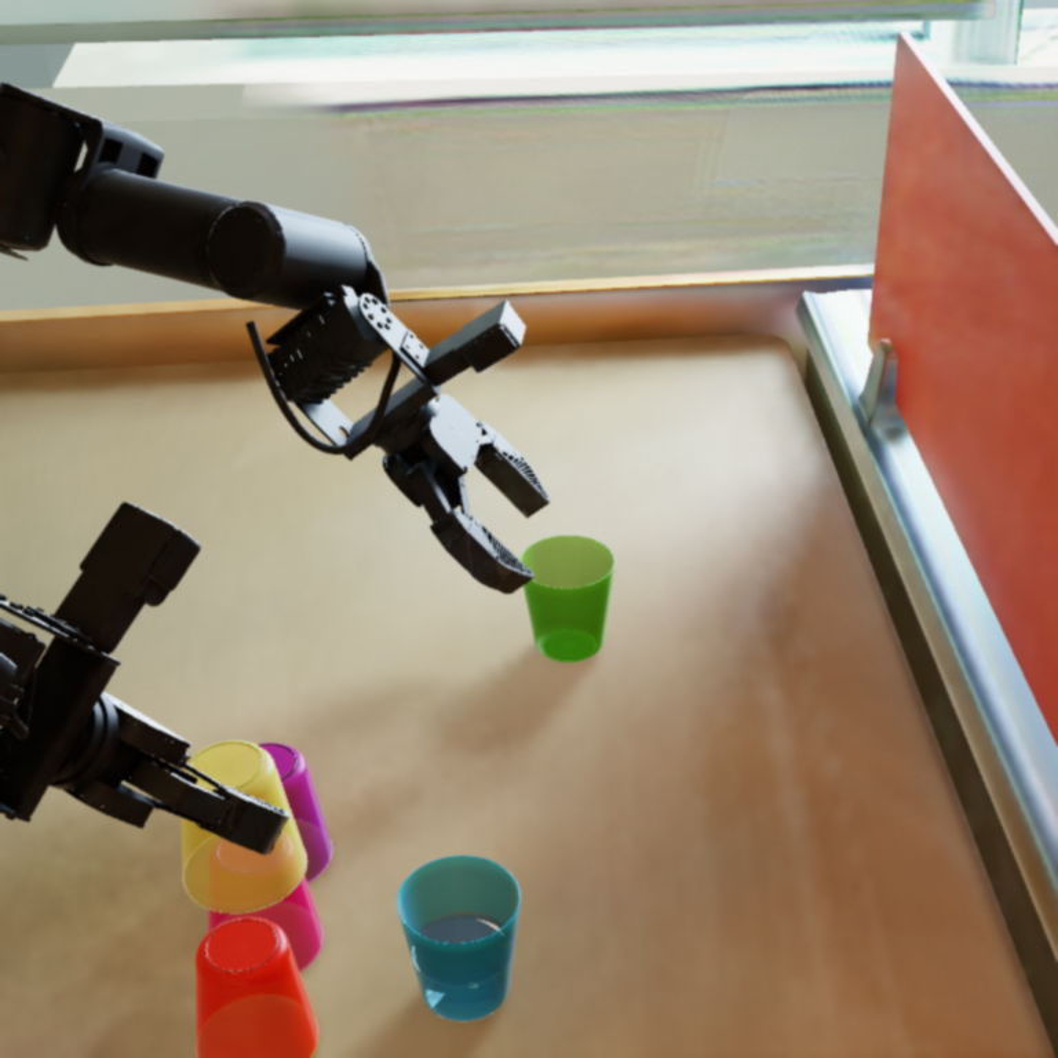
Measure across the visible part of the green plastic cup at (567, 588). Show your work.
True span ~ 10.4 cm
Edge pixels: (567, 536), (567, 662)
Apparent span = 662 - 536 = 126 px
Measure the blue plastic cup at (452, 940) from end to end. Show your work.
True span ~ 10.2 cm
Edge pixels: (443, 1017), (464, 855)
Apparent span = sqrt((464 - 443)**2 + (1017 - 855)**2) = 163 px
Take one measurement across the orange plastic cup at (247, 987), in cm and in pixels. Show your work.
True span ~ 6.7 cm
Edge pixels: (195, 987), (304, 987)
Apparent span = 304 - 195 = 109 px
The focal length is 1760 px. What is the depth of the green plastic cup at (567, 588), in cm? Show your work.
Distance = focal length * true span / apparent span = 1760 * 10.4 / 126 = 145.3 cm
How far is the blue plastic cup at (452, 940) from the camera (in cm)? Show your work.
Distance = focal length * true span / apparent span = 1760 * 10.2 / 163 = 110.1 cm
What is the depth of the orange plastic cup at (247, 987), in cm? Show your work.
Distance = focal length * true span / apparent span = 1760 * 6.7 / 109 = 108.2 cm
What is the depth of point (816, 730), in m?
1.364
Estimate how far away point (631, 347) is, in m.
1.923
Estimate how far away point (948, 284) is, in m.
1.444
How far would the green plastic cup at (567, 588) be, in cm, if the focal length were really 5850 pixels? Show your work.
Distance = focal length * true span / apparent span = 5850 * 10.4 / 126 = 482.9 cm
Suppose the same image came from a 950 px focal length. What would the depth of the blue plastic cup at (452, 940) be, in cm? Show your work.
Distance = focal length * true span / apparent span = 950 * 10.2 / 163 = 59.4 cm
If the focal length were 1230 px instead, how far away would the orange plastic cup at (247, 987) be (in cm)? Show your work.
Distance = focal length * true span / apparent span = 1230 * 6.7 / 109 = 75.6 cm
